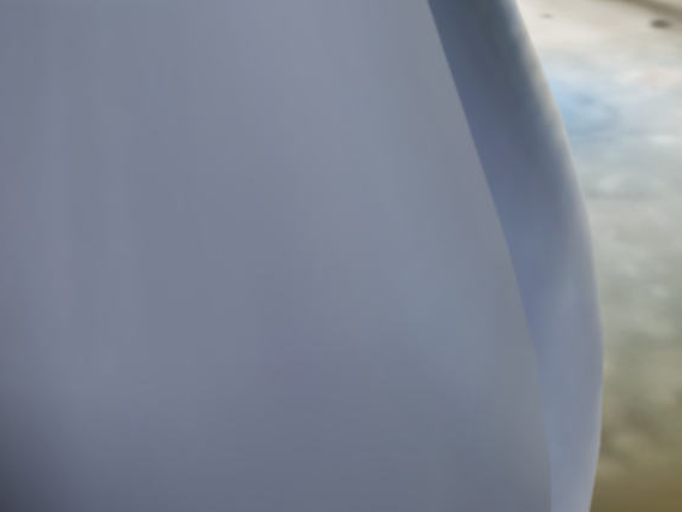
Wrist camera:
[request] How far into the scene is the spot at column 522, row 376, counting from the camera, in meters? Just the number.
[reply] 0.066
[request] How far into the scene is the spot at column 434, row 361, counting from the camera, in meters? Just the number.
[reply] 0.060
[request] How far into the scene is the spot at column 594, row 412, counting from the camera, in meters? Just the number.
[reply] 0.078
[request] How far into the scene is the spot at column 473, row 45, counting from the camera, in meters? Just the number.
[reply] 0.061
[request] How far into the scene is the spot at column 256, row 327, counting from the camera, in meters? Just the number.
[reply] 0.056
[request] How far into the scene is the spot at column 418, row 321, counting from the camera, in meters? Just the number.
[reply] 0.059
